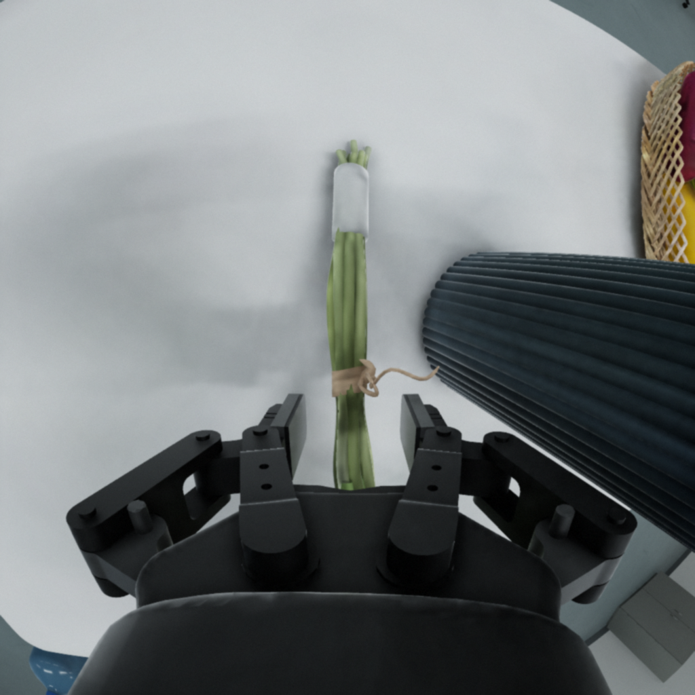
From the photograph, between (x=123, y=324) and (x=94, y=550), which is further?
(x=123, y=324)

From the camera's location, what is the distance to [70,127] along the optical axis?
136 mm

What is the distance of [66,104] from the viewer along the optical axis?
0.131 m

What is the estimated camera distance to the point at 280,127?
170 millimetres

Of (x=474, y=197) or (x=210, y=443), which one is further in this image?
(x=474, y=197)

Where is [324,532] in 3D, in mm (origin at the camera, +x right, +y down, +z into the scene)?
(-5, 39, 69)

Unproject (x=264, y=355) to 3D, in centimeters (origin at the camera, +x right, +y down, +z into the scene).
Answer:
(-4.6, 0.4, 19.7)

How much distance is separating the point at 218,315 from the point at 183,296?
0.072 ft

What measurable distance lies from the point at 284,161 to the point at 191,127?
0.185ft

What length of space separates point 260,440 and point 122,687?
92mm

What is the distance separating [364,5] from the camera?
0.520ft

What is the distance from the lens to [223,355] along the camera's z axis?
191 mm

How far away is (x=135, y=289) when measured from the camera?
17.0 cm

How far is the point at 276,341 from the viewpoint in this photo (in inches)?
7.76

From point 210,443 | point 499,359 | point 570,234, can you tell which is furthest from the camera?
point 570,234

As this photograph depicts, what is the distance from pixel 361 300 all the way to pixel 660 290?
4.67 inches

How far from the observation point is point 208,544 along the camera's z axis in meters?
0.062
